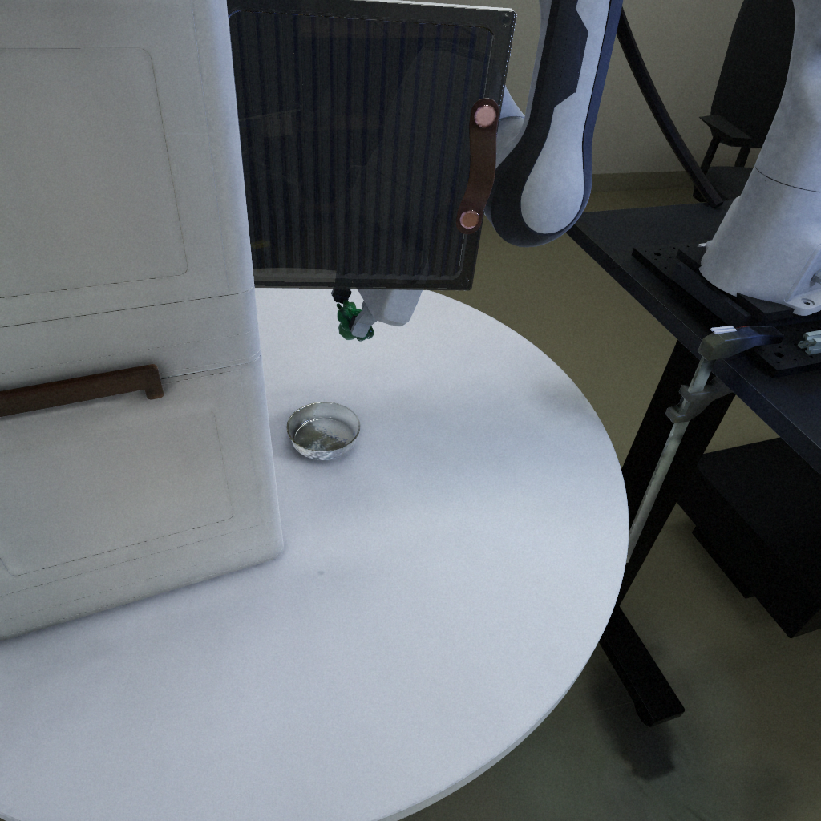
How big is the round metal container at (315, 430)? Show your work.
Actual size ~ 9.3 cm
Edge pixels: (287, 430), (359, 430)
Apparent size = 359 - 287 = 72 px
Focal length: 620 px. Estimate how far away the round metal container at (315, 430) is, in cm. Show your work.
Depth = focal length * actual size / apparent size = 620 * 9.3 / 72 = 80.1 cm
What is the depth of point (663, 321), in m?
0.87
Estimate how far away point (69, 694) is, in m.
0.56
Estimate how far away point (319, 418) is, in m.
0.85
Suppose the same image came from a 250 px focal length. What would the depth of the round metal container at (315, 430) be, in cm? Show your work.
Depth = focal length * actual size / apparent size = 250 * 9.3 / 72 = 32.3 cm
